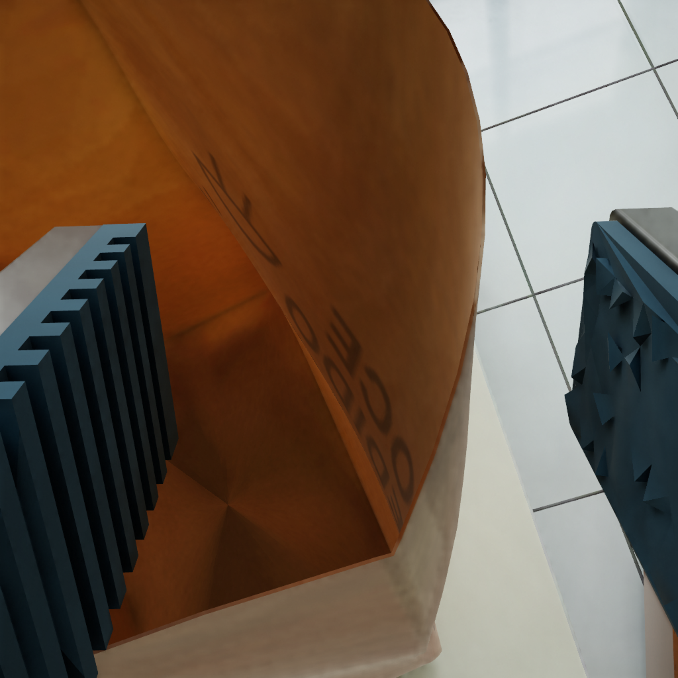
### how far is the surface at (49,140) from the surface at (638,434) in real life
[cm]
distance from the surface at (638,434) to the surface at (49,140) is roughly 20.1 cm

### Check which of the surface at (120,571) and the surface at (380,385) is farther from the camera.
Between the surface at (380,385) and the surface at (120,571), the one that lies farther from the camera is the surface at (380,385).

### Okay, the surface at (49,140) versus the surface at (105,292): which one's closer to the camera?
Of the surface at (49,140) and the surface at (105,292), the shallower in depth is the surface at (105,292).

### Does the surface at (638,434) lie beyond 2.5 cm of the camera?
Yes

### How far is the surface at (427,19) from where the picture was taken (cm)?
The distance between the lens and the surface at (427,19) is 7.7 cm.

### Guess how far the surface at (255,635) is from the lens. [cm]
The surface at (255,635) has a depth from the camera of 7.0 cm.

